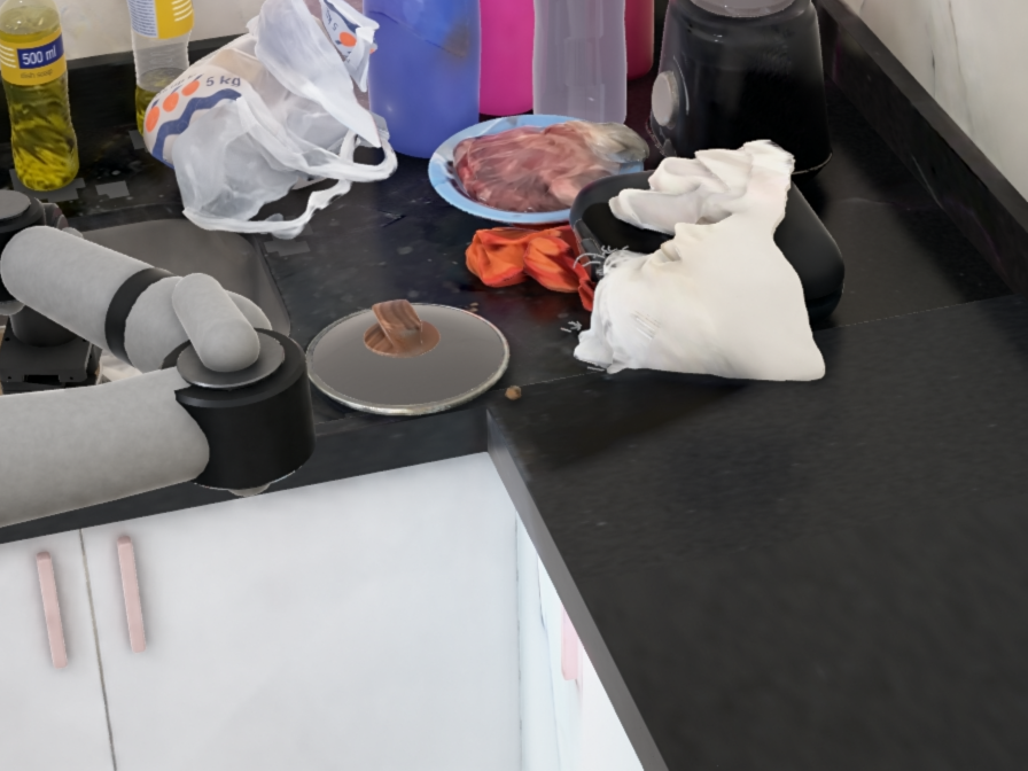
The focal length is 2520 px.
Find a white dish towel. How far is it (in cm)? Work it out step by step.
Location: (694, 322)
Opposite edges: (699, 151), (699, 372)
Size in the image = 372 - 151 = 221 px
Real size: about 20.3 cm
Depth = focal length * real size / size in the image = 2520 * 20.3 / 221 = 231.5 cm
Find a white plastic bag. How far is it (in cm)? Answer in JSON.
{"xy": [295, 122], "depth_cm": 243.9}
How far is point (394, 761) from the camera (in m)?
2.404
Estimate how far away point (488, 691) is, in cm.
238.7
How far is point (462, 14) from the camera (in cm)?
245.0
